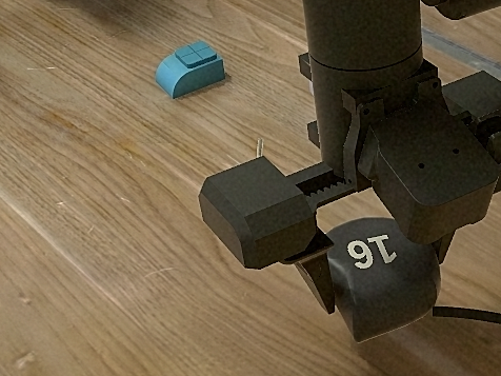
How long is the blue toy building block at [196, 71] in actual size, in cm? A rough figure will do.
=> 6 centimeters end to end.
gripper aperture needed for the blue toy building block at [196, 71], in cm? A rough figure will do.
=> Somewhere near 4 centimeters.
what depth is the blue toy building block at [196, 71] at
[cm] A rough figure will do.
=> 87 centimeters from the camera.
